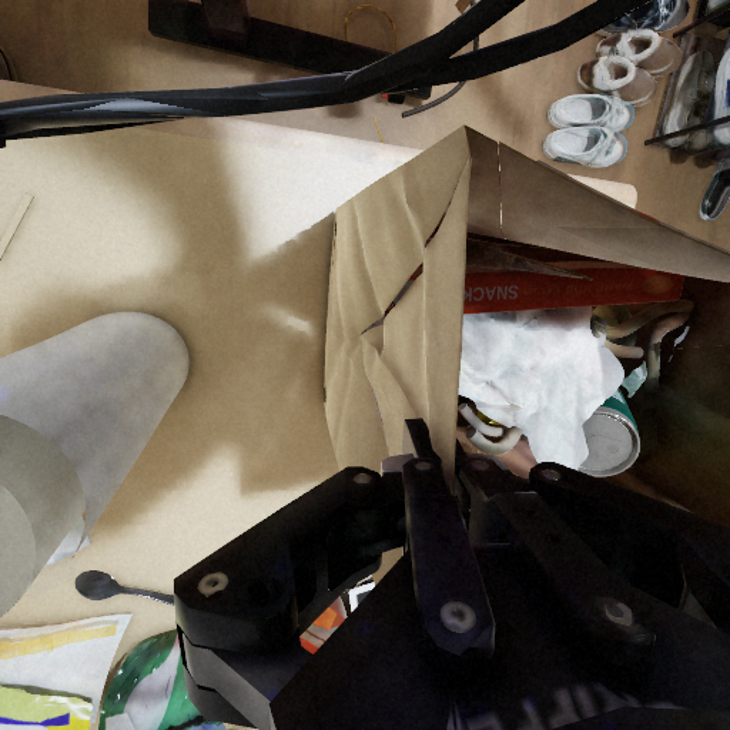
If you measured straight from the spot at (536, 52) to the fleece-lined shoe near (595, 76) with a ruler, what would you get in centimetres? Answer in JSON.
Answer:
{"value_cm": 142.1}
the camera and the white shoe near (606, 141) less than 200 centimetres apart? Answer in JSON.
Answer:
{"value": true}
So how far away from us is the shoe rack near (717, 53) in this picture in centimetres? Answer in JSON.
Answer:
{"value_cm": 127.5}
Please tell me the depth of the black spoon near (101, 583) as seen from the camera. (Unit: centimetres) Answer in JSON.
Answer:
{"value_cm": 50.4}
